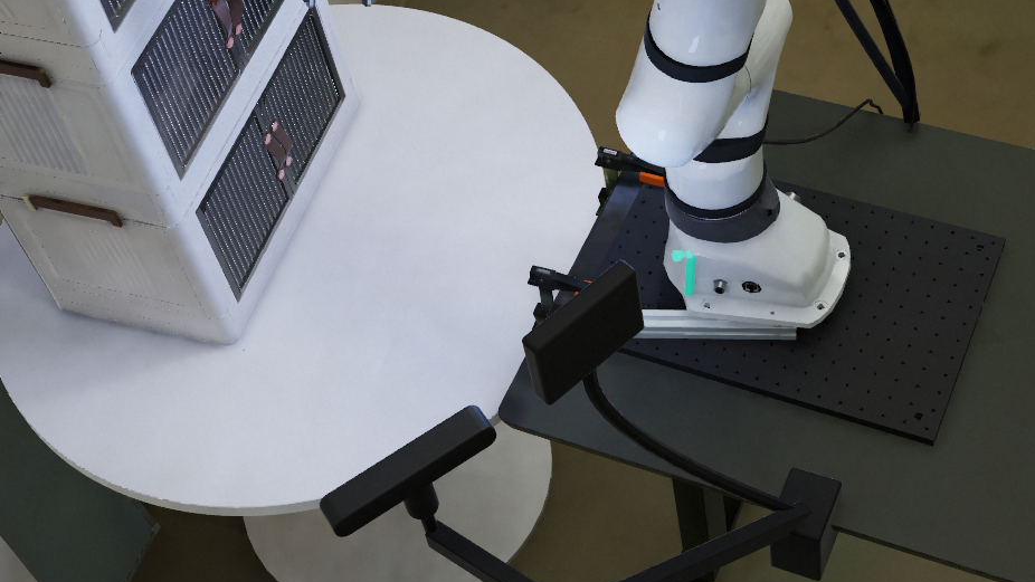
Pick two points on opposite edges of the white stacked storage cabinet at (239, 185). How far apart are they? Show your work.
True size ≈ 53.7 cm
Endpoints: (60, 308), (360, 102)
Size in pixels = √((360 - 60)² + (308 - 102)²) = 364 px
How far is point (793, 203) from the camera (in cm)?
200.8
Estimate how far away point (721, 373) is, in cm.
202.4
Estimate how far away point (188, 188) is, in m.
2.18
